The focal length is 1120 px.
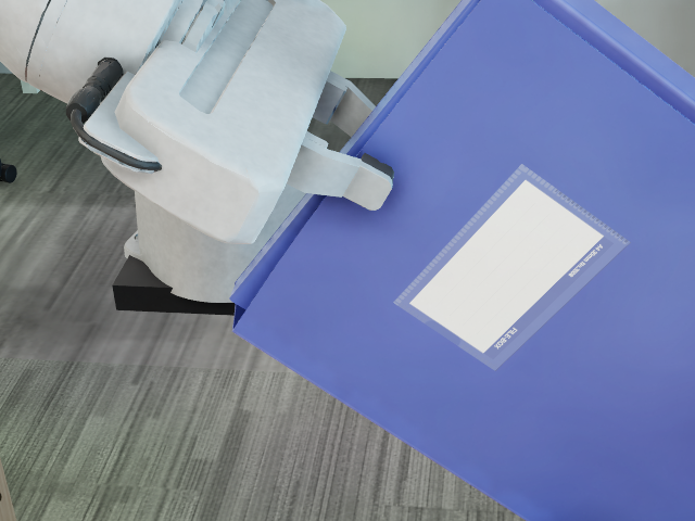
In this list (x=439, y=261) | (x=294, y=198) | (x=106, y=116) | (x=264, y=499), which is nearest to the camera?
(x=106, y=116)

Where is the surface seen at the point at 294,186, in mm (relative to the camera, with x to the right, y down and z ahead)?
(-23, -33, 497)

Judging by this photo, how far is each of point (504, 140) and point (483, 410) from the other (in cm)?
15.4

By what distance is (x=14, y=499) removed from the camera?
2.00 metres

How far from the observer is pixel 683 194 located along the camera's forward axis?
1.648ft

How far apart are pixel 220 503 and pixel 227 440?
0.555 ft

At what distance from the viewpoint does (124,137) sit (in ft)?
1.43

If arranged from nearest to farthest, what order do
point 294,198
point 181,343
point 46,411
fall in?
point 294,198 < point 46,411 < point 181,343

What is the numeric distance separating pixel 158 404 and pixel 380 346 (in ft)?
5.62

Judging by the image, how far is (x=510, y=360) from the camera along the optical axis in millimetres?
562

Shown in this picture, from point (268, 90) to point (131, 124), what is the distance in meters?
0.08

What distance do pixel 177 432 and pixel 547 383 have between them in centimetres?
165.3

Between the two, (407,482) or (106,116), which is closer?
(106,116)

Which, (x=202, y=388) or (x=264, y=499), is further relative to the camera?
(x=202, y=388)

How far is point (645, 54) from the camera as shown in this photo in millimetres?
486

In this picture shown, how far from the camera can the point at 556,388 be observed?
0.57 m

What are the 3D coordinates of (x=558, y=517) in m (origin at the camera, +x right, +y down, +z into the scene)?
(0.115, 0.140, 0.613)

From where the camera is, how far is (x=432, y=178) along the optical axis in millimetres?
515

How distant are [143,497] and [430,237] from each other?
157.5cm

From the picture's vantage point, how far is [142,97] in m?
0.44

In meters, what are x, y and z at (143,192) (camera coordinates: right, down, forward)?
(-0.081, -0.027, 0.447)

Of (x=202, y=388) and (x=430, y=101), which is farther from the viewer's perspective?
(x=202, y=388)

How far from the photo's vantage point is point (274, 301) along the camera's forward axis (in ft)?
1.85
